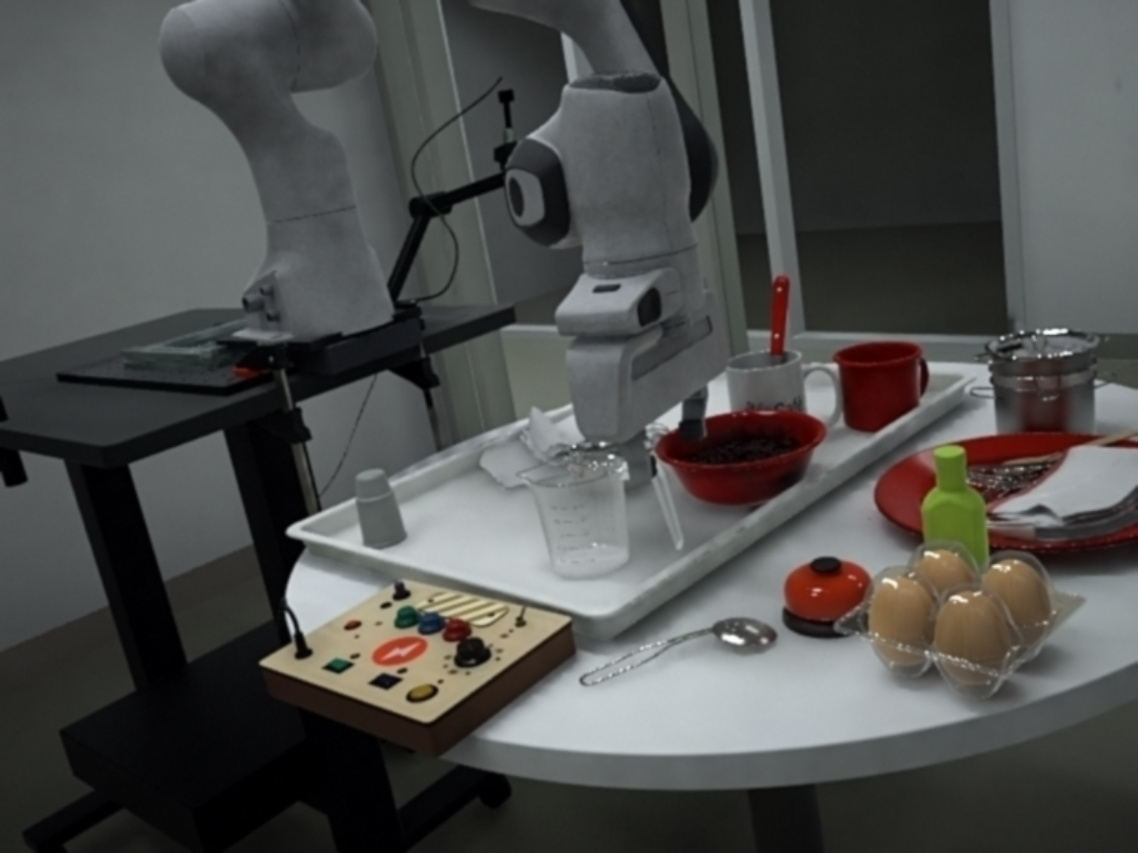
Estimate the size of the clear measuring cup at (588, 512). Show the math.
Actual span ≈ 11.3 cm
Edges: (566, 455), (610, 569)
Apparent span = √((610 - 566)² + (569 - 455)²) = 122 px
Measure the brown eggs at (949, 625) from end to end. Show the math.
Actual span ≈ 10.4 cm
Edges: (907, 676), (1012, 550)
Apparent span = √((1012 - 907)² + (676 - 550)²) = 164 px
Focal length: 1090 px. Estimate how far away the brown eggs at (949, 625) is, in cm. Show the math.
Distance from the camera = focal length × actual span / apparent span = 1090 × 10.4 / 164 = 69.1 cm
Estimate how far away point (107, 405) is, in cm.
131.3
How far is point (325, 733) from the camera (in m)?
1.559
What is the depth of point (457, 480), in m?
1.237
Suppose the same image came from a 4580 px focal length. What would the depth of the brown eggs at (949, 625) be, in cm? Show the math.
Distance from the camera = focal length × actual span / apparent span = 4580 × 10.4 / 164 = 290.4 cm
